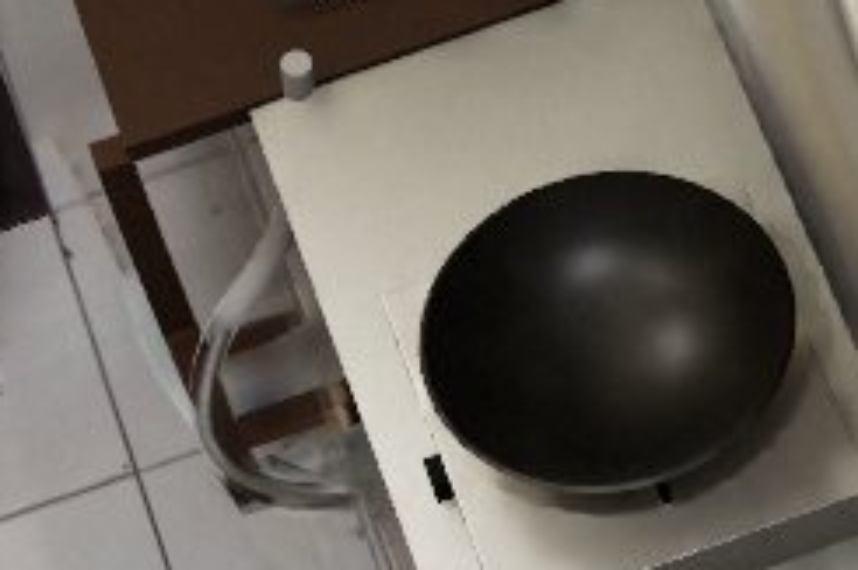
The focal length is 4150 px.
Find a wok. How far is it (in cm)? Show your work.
Position in the image: (635, 278)
Edges: (421, 332), (794, 332)
Apparent size = 794 - 421 = 373 px
Actual size ~ 36.1 cm
Distance = focal length * actual size / apparent size = 4150 * 36.1 / 373 = 401.6 cm
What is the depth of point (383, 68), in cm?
435.5
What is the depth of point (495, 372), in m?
4.029
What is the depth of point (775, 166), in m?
4.259
